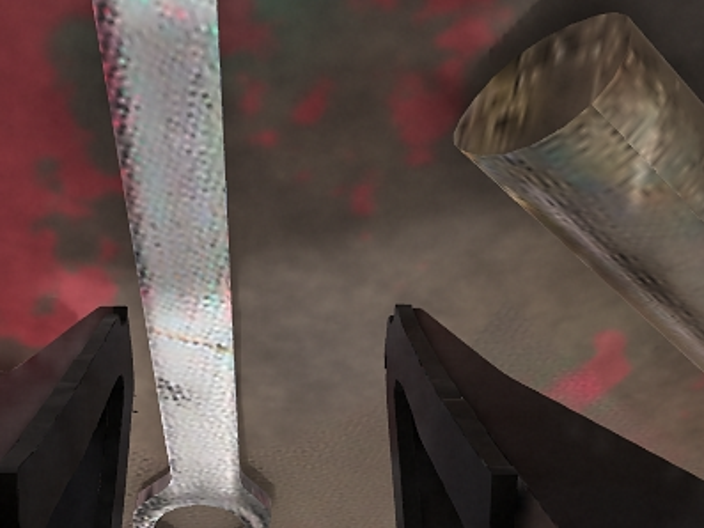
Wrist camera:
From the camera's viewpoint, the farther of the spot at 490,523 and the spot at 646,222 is the spot at 646,222.
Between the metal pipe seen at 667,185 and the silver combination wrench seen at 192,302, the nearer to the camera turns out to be the metal pipe.
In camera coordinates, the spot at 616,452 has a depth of 103 millimeters.
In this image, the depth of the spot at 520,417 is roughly 111 millimeters.
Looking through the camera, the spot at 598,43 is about 197 millimeters away.
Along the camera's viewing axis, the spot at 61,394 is 113 millimeters out.
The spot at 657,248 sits 216 millimeters from the camera.
